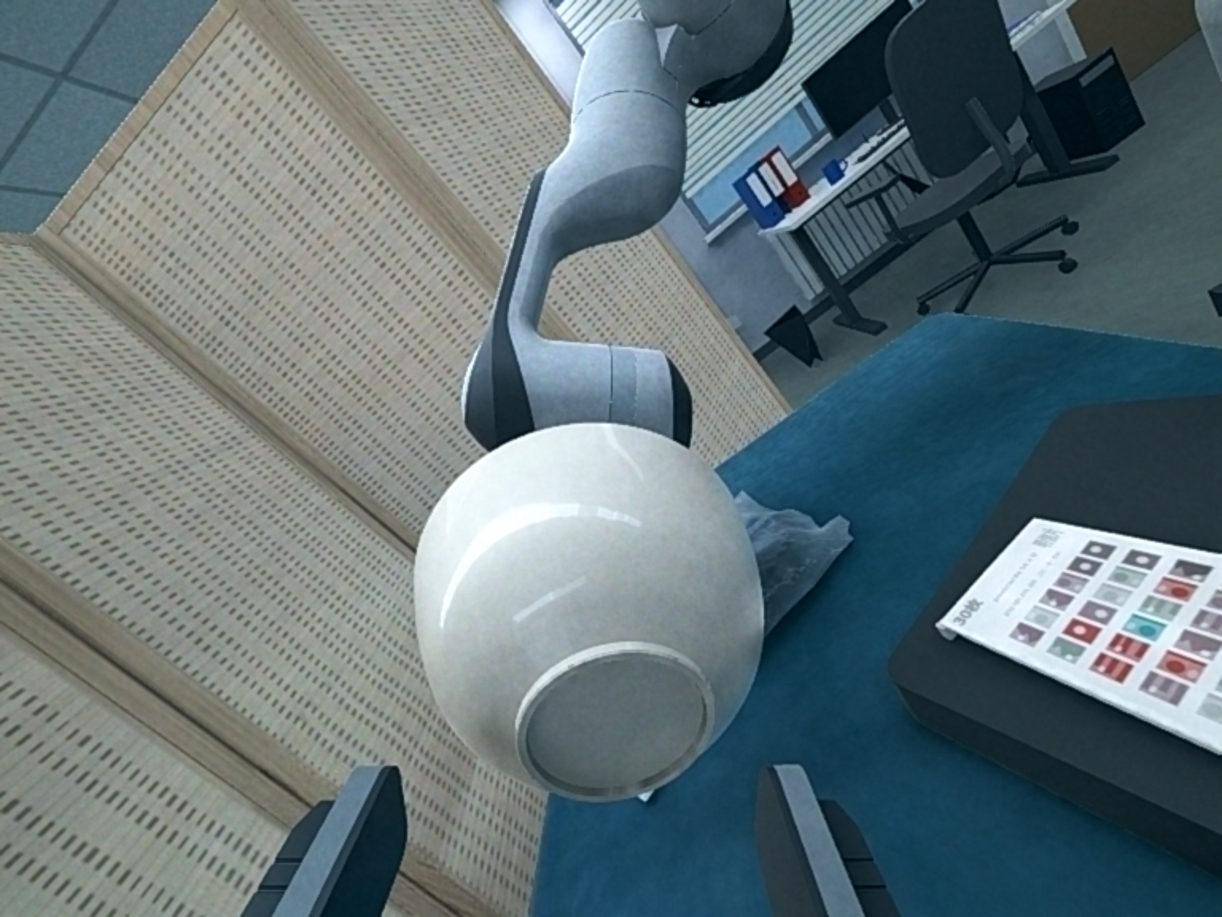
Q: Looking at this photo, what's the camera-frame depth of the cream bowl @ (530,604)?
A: Approximately 12.5 centimeters
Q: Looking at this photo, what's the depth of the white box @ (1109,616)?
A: Approximately 27.1 centimeters
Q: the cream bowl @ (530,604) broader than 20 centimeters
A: No
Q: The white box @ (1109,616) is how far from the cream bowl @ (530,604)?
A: Approximately 31.5 centimeters
